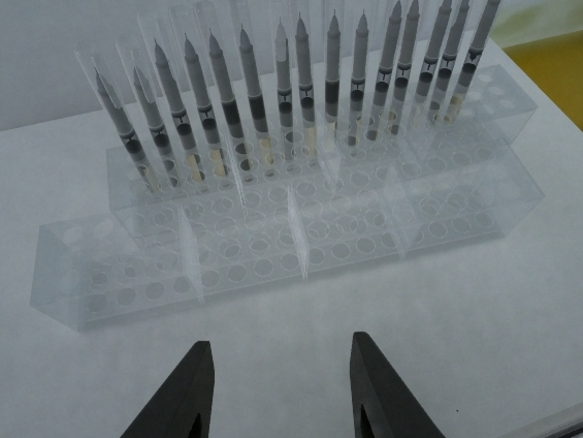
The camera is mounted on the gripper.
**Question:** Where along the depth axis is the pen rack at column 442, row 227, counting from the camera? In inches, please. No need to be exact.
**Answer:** The camera is 11 in from the pen rack at column 442, row 227.

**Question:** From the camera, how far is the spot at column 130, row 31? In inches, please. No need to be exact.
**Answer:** About 12 in from the camera.

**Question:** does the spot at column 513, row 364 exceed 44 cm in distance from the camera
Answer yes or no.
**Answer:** no

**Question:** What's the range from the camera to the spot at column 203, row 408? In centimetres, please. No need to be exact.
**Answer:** Roughly 9 cm from the viewpoint.

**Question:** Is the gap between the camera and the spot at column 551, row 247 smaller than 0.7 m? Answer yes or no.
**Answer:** yes

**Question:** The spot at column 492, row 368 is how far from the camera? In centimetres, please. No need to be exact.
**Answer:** Looks like 24 cm.

